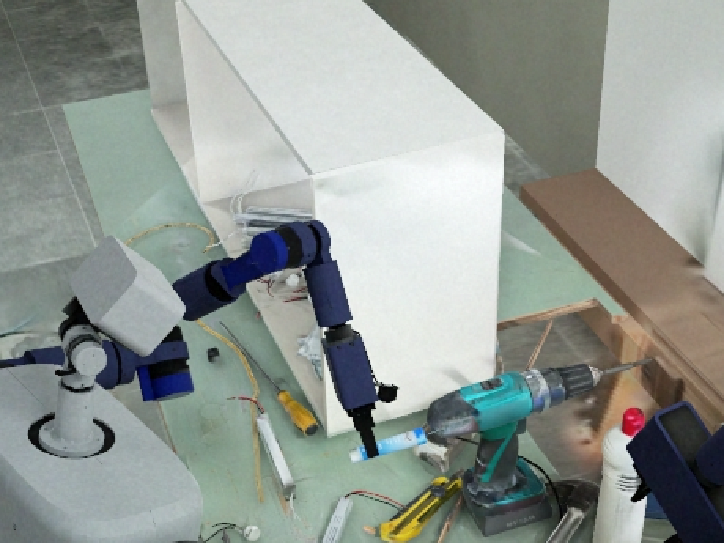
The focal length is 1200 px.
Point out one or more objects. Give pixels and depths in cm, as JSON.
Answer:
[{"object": "teal cordless drill", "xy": [498, 482], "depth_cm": 170.7}, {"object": "yellow screwdriver", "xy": [299, 419], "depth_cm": 190.5}, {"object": "yellow utility knife", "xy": [435, 491], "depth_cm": 177.0}]

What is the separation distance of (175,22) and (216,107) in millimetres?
484

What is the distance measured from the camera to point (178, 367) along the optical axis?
1.759 metres

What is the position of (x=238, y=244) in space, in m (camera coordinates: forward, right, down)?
(2.359, -0.244, -0.053)

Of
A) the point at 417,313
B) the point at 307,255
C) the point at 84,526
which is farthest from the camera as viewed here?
the point at 417,313

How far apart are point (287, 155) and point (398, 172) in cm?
85.3

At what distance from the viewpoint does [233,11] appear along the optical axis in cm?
216.5

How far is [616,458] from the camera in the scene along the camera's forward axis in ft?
5.135

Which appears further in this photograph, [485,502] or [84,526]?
[485,502]

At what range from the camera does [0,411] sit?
127.2cm

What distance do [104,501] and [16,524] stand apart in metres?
0.096

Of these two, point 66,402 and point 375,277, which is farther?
point 375,277

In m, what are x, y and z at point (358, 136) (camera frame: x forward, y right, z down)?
(1.748, -0.006, -0.198)

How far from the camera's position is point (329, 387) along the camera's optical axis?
1856mm

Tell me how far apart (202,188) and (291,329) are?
1.631 feet

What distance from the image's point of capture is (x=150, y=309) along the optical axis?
1.172 m

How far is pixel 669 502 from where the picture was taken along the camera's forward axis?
1262mm

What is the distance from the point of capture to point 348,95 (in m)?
1.861
